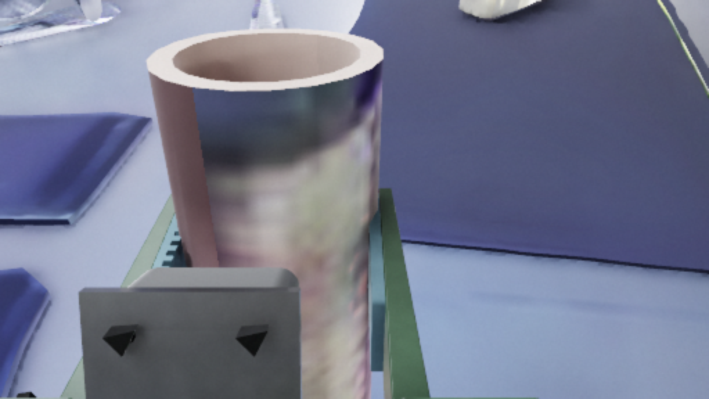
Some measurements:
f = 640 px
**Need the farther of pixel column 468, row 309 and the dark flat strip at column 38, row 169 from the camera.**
The dark flat strip at column 38, row 169

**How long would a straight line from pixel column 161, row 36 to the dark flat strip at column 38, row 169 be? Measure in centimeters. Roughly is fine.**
26 cm

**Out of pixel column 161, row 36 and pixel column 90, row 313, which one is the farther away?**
Pixel column 161, row 36

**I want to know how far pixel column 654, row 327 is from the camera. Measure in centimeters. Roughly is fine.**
31 cm

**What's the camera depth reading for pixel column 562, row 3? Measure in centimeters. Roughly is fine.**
67 cm

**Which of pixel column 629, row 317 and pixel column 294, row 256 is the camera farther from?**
Pixel column 629, row 317

